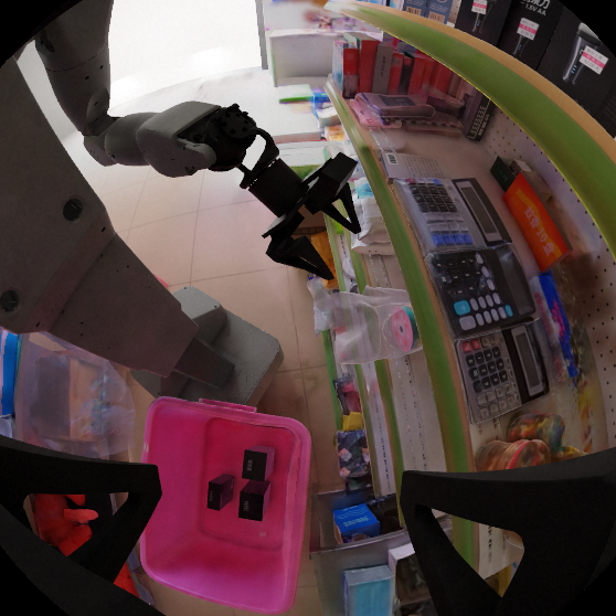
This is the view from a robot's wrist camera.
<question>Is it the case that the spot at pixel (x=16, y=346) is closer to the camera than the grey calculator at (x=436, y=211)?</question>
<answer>nope</answer>
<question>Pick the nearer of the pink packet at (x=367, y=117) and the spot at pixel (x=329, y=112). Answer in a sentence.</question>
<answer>Of the spot at pixel (x=329, y=112) and the pink packet at (x=367, y=117), the one nearer the lens is the pink packet at (x=367, y=117).</answer>
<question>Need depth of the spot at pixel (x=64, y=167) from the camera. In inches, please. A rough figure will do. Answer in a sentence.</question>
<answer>Along the camera's viewing axis, the spot at pixel (x=64, y=167) is 6 in out.</answer>
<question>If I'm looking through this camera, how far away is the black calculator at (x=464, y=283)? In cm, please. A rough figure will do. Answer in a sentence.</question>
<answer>The range from the camera to the black calculator at (x=464, y=283) is 32 cm.</answer>
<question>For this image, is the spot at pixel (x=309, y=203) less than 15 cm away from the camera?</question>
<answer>nope</answer>
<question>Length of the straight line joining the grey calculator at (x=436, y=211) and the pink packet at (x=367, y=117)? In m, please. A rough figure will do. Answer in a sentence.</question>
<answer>A string stretched from the grey calculator at (x=436, y=211) to the pink packet at (x=367, y=117) would measure 0.33 m.</answer>
